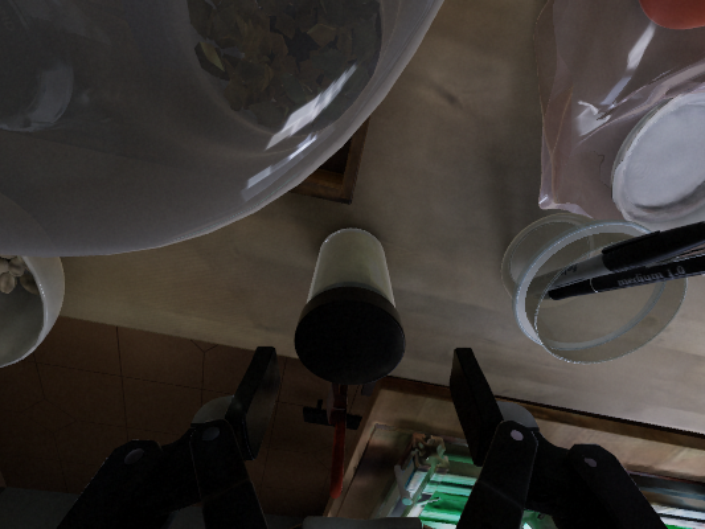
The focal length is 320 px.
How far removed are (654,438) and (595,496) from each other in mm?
506

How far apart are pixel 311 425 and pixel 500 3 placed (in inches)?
70.92

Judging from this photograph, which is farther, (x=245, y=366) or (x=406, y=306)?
(x=245, y=366)

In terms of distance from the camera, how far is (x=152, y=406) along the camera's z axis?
63.64 inches

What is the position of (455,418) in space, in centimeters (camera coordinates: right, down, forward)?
(13.0, 19.3, 39.5)

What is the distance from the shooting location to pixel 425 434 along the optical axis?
0.404 metres

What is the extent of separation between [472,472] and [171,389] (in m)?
1.588

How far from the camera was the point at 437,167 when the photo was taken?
215 millimetres

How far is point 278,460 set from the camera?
179.5 cm

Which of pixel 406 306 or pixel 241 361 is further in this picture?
pixel 241 361

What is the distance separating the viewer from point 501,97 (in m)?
0.196

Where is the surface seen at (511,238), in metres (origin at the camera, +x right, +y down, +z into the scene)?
(0.120, -0.019, 0.237)

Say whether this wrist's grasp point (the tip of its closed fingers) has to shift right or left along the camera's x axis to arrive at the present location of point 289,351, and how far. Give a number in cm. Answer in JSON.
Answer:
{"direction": "left", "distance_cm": 6.2}

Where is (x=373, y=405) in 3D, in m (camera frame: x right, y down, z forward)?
(0.027, 0.171, 0.388)

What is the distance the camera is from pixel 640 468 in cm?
43.1

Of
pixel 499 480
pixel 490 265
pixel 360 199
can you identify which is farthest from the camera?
pixel 490 265

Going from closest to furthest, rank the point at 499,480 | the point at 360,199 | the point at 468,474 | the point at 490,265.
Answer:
the point at 499,480 → the point at 360,199 → the point at 490,265 → the point at 468,474

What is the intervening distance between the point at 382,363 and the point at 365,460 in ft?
1.127

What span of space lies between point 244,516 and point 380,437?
14.58 inches

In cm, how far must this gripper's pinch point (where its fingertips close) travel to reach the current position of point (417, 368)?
16.5

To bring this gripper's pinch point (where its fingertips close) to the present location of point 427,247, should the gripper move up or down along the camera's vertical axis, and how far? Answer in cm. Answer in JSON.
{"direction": "up", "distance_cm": 5.2}

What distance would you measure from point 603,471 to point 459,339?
0.198 m

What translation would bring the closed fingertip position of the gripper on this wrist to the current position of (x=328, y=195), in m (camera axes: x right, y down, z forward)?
(-0.019, -0.076, 0.023)

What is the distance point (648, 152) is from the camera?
8.00 inches

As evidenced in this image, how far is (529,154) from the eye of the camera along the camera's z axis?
0.688 ft

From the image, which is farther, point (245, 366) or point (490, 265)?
point (245, 366)

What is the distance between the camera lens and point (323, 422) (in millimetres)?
1509
